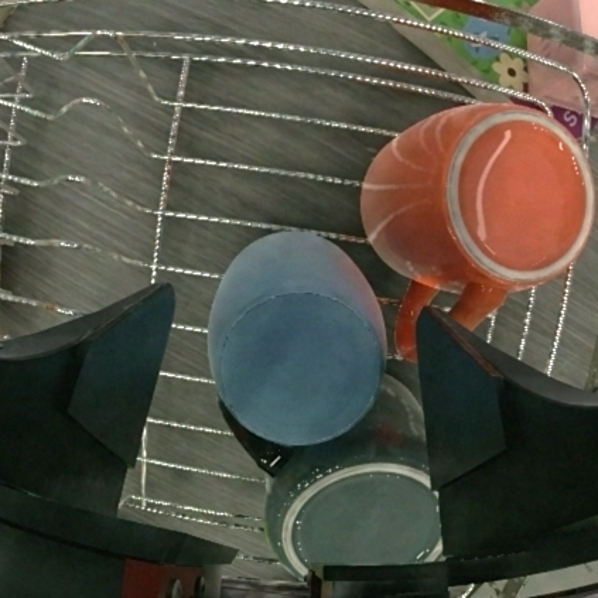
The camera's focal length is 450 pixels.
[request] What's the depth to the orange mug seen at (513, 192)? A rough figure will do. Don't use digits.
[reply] Thirteen centimetres
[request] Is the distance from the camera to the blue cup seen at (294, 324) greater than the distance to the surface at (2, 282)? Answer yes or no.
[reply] No
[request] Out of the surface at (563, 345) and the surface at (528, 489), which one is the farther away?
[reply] The surface at (563, 345)
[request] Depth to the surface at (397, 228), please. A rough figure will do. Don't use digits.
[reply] Seventeen centimetres
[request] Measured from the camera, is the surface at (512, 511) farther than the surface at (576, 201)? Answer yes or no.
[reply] No
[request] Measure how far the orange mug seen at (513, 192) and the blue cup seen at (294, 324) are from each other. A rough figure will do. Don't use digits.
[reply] Eight centimetres
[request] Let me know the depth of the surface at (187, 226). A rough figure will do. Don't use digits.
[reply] Twenty-six centimetres
